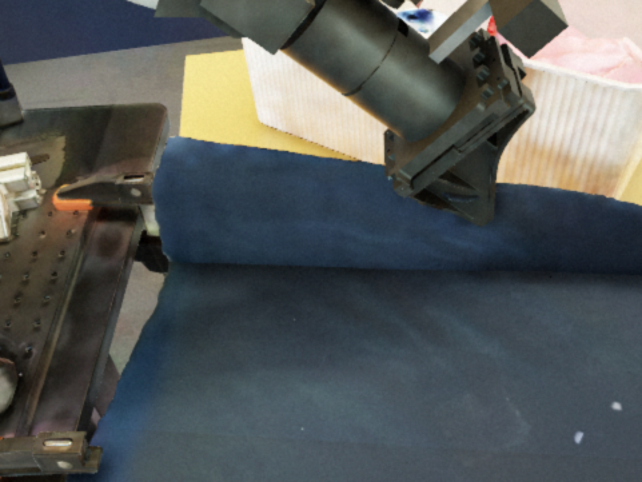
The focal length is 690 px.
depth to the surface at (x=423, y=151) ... 42.7 cm
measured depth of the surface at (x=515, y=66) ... 42.7 cm
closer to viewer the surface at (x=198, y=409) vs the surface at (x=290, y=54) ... The surface at (x=290, y=54)
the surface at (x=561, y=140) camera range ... 53.9 cm
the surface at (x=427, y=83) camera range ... 40.9 cm
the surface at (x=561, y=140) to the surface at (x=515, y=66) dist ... 13.3 cm
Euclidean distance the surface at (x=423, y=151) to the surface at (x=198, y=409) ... 24.4 cm
